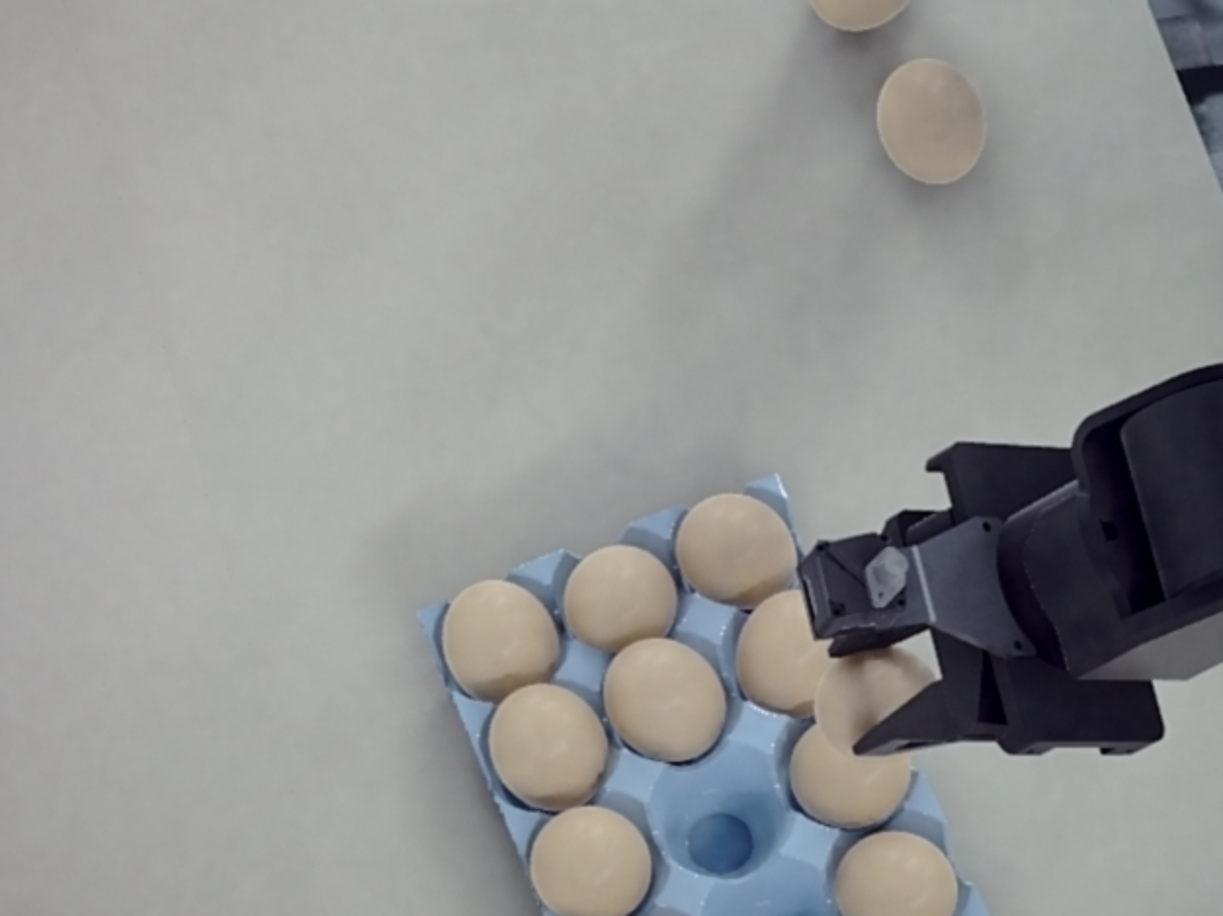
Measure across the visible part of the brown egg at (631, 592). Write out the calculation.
Physical size ≈ 4.0 cm
Edge pixels: (566, 616), (671, 579)
Apparent size = √((671 - 566)² + (616 - 579)²) = 111 px
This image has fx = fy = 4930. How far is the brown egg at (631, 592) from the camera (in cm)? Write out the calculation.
Depth = focal length · physical size / apparent size = 4930 · 4.0 / 111 = 177.7 cm
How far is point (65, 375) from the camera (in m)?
1.865
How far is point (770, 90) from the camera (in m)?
1.910
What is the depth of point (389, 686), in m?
1.810
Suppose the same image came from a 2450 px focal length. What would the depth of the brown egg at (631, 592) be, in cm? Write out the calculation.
Depth = focal length · physical size / apparent size = 2450 · 4.0 / 111 = 88.3 cm
